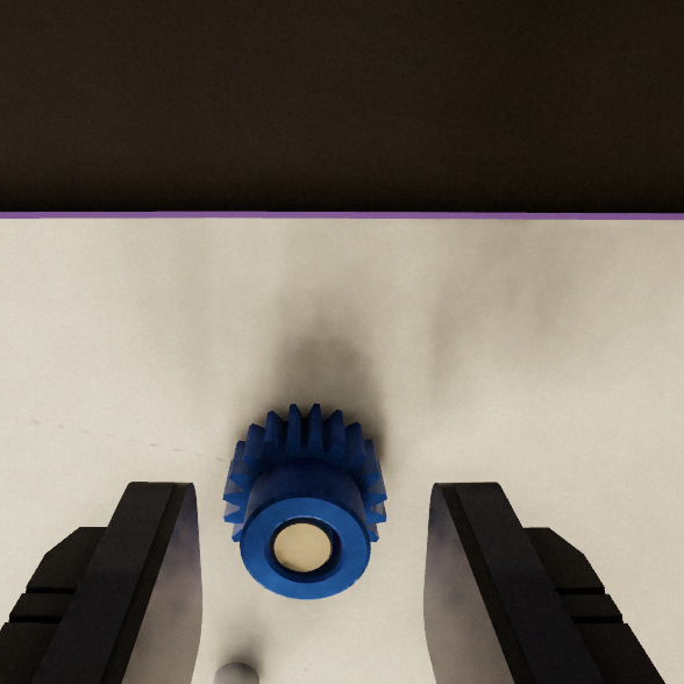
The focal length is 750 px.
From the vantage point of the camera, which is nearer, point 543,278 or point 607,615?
point 607,615

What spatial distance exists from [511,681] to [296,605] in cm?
6.7

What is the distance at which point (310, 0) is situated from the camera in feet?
0.313

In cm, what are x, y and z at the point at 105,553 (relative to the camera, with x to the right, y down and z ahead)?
(-2.2, 2.0, 6.7)

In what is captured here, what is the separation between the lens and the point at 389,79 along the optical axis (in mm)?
99

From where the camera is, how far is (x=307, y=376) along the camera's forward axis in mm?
104

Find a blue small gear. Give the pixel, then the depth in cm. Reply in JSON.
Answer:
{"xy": [329, 491], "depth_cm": 8.9}

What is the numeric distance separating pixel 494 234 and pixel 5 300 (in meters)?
0.066

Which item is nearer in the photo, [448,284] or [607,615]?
[607,615]

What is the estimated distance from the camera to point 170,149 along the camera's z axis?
0.328ft

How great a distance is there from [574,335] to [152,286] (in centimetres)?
5.7

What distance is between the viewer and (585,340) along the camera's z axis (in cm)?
10.4

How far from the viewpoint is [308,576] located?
9.1 cm

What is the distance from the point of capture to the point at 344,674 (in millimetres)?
120

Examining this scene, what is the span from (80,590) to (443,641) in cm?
3.8

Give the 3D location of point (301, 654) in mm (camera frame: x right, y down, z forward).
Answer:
(-7, 51, 119)

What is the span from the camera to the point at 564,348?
10.4cm
